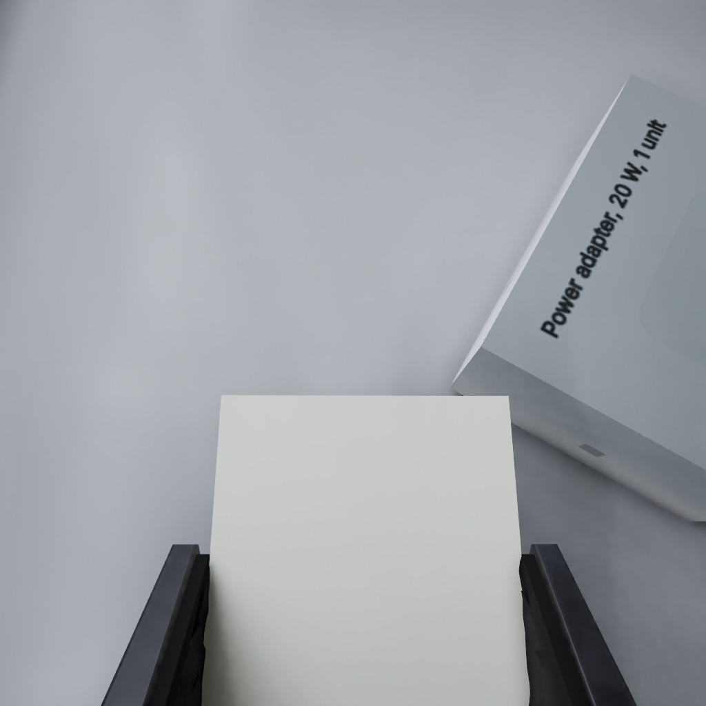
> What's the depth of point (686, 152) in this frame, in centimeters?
15.7 cm
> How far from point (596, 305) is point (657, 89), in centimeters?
7.2 cm
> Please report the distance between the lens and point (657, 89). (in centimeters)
16.3 cm
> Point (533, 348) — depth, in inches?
5.5 in
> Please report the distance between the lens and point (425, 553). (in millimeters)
88 mm
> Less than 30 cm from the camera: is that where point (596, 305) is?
Yes
